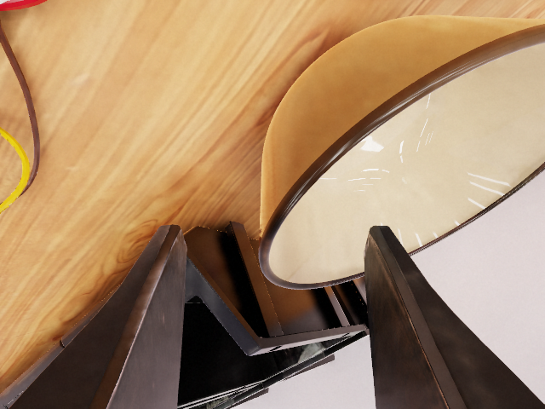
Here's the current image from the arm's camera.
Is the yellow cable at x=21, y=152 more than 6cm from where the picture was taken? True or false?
True.
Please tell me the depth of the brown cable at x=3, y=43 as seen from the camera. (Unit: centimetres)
About 8.3cm.
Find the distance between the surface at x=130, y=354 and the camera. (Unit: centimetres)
About 6.7cm.
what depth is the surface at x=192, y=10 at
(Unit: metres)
About 0.097m.
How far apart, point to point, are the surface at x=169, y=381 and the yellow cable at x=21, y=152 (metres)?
About 0.081m.
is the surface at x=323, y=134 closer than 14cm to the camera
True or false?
True.
